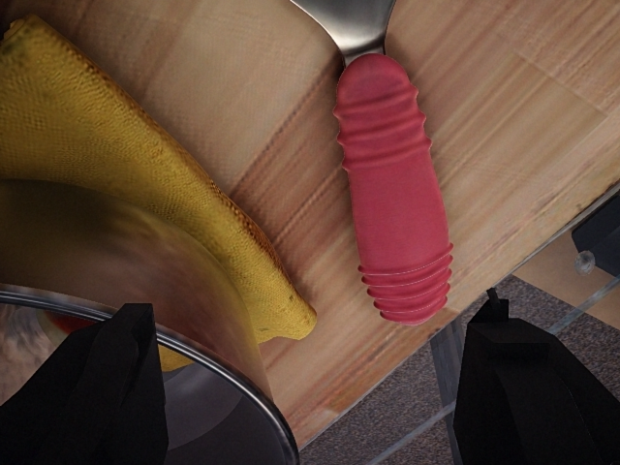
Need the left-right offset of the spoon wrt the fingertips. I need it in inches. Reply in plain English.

Relative to the jaws, the side-to-side position of the spoon is 0.8 inches to the right.

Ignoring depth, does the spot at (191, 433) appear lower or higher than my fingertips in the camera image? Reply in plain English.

In the camera image, the spot at (191, 433) appears lower than the fingertips.

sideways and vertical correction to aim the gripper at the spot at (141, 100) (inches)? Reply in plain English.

In its own frame, the gripper should go toward the spot at (141, 100) by 1.4 inches to the left and 0.6 inches up.

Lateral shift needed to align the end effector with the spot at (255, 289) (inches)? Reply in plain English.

The arm's lateral step to align the jaws with the spot at (255, 289) is 0.5 inches to the left.

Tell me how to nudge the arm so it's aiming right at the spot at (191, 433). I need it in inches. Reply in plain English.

To face the spot at (191, 433) head-on, the hand should translate 1.3 inches to the left and 3.2 inches down.

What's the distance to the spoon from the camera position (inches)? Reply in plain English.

Along the camera's viewing axis, the spoon is 5.9 inches out.

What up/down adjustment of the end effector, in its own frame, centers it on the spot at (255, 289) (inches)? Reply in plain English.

The up/down offset of the spot at (255, 289) from the tool axis, in the gripper's frame, is 1.3 inches down.

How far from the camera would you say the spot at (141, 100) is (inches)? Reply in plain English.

The spot at (141, 100) is at a depth of 6.0 inches.

